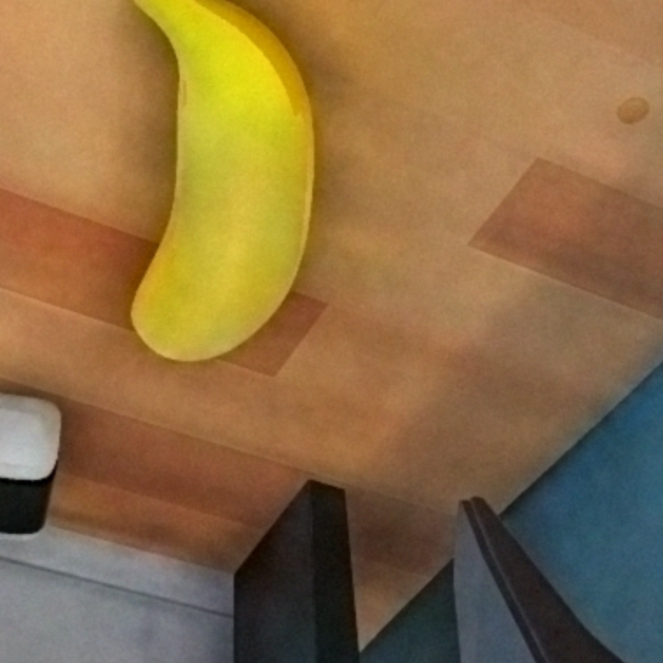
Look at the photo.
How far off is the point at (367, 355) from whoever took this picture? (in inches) The depth is 13.0 inches.
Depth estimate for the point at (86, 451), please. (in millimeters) Estimated at 350 millimeters.
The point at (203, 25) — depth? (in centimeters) It's 23.9 centimeters away.
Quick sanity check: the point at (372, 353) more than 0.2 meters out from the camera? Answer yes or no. yes
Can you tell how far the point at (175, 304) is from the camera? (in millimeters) It's about 278 millimeters away.
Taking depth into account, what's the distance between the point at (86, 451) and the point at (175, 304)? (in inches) Estimated: 3.5 inches.
